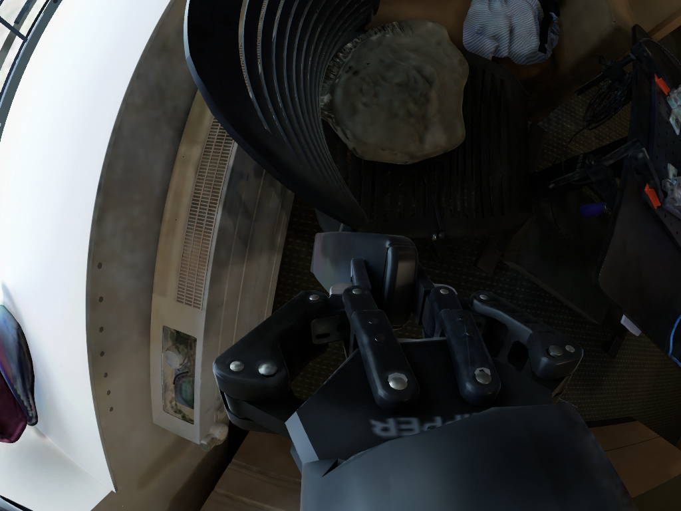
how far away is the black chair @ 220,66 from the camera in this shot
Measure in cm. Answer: ~17.0cm
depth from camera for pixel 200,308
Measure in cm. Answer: ~44.8cm
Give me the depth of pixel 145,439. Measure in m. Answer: ~0.440m
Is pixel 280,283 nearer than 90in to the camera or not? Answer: yes
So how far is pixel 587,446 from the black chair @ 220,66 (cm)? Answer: ~25.4cm
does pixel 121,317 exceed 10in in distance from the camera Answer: yes
